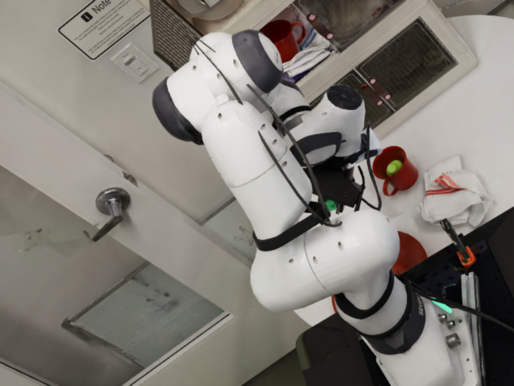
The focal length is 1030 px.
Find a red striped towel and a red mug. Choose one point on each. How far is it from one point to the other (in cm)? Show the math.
Red striped towel: pixel (456, 206), depth: about 235.4 cm
Red mug: pixel (399, 181), depth: about 248.3 cm
Offset across the image: about 12.8 cm
Depth offset = 248.3 - 235.4 = 12.9 cm
Total distance = sqrt(offset across the image^2 + depth offset^2) = sqrt(12.8^2 + 12.9^2) = 18.2 cm
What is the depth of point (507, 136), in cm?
241.3
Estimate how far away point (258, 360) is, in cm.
343.3
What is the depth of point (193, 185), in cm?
303.0
